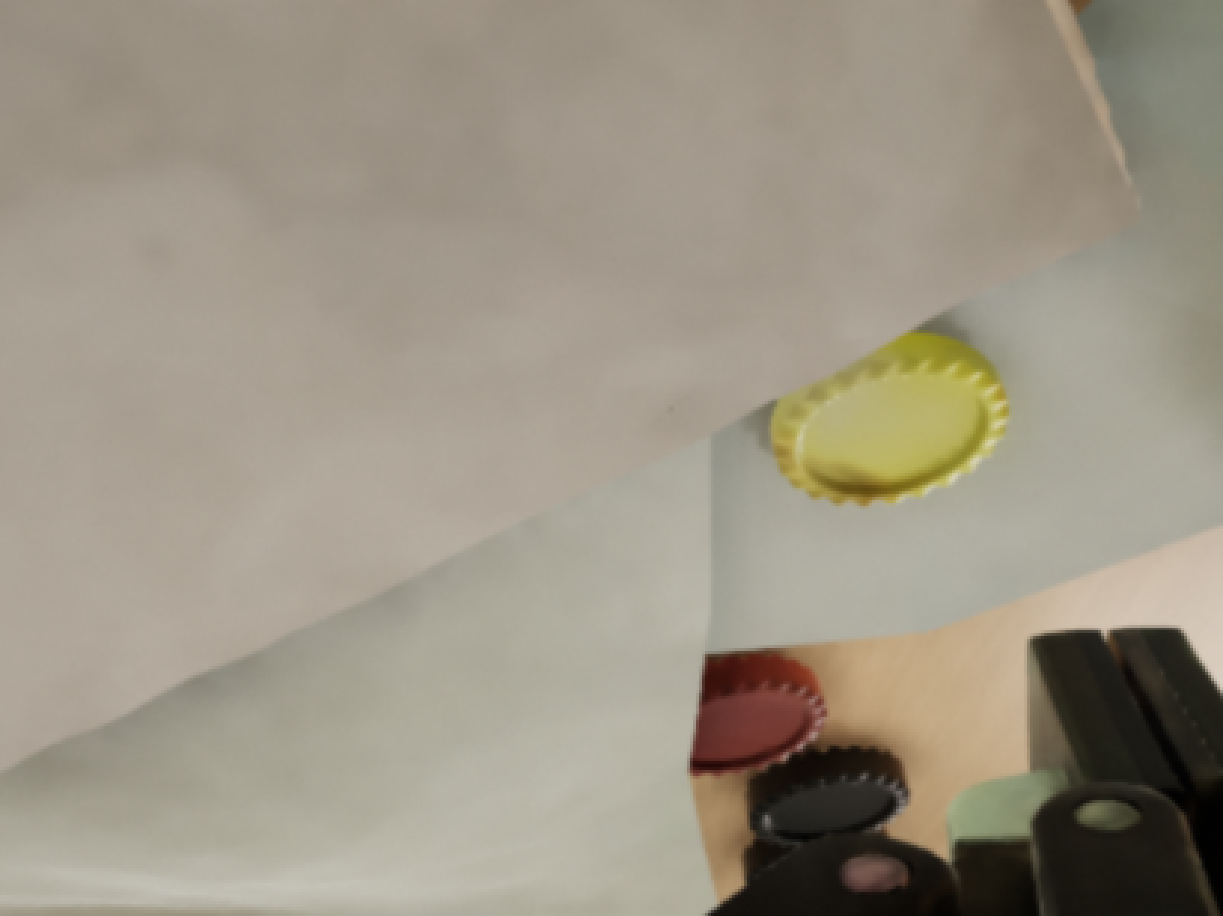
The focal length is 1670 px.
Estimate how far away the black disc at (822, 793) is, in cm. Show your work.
Real size ≈ 3.1 cm
Endpoints: (747, 807), (907, 778)
Size in pixels = √((907 - 747)² + (807 - 778)²) = 163 px
Distance from the camera = focal length · real size / size in pixels = 1670 · 3.1 / 163 = 31.8 cm
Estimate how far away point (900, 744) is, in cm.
32.1
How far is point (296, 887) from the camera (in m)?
0.29
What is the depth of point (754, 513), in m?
0.24
